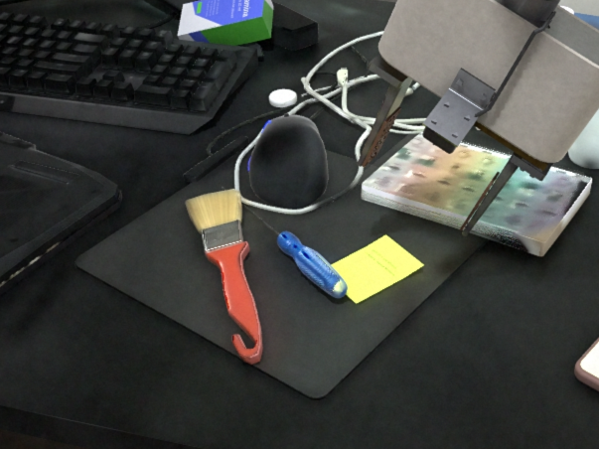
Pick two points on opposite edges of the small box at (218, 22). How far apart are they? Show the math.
Physical size ≈ 10.8 cm
Endpoints: (177, 32), (272, 10)
Size in pixels = sqrt((272 - 177)^2 + (32 - 10)^2) = 98 px
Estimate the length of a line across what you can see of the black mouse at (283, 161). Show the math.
Physical size ≈ 6.8 cm
Endpoints: (248, 165), (326, 158)
Size in pixels = sqrt((326 - 248)^2 + (165 - 158)^2) = 78 px
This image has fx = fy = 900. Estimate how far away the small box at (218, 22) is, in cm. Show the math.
Depth = focal length * physical size / size in pixels = 900 * 10.8 / 98 = 99.2 cm
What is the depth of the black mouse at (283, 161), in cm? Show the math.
Depth = focal length * physical size / size in pixels = 900 * 6.8 / 78 = 78.5 cm
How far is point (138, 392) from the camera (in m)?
0.597
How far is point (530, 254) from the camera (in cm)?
73.2
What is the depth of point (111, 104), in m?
0.892
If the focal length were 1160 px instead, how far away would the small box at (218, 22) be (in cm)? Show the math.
Depth = focal length * physical size / size in pixels = 1160 * 10.8 / 98 = 127.8 cm
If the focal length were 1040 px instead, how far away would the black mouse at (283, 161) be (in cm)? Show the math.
Depth = focal length * physical size / size in pixels = 1040 * 6.8 / 78 = 90.7 cm
